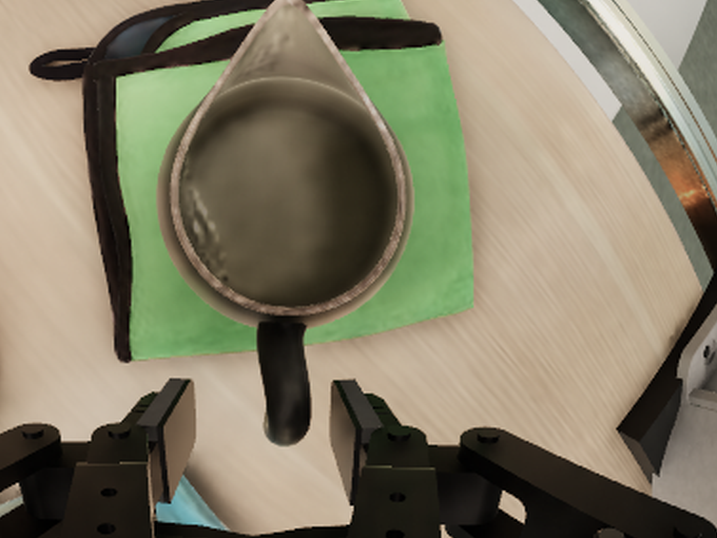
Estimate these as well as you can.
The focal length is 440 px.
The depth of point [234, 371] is 18.7 centimeters.
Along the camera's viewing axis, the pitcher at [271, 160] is 16.4 centimeters out.
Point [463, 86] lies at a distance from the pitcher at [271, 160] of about 10.3 centimeters.
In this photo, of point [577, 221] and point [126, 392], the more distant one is point [577, 221].
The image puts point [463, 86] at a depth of 19.6 centimeters.
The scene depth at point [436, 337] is 20.4 centimeters.
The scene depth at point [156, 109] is 15.8 centimeters.
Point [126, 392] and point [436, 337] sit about 14.8 centimeters from each other.
